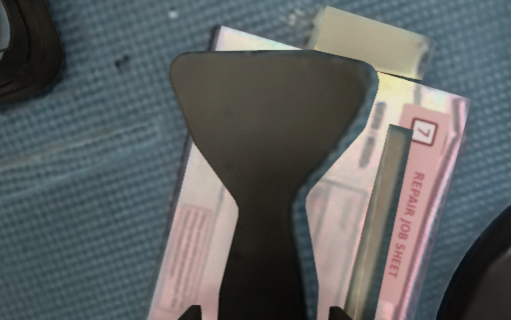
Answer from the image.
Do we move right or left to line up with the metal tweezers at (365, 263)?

right

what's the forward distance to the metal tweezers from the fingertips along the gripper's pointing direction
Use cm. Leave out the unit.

2.6

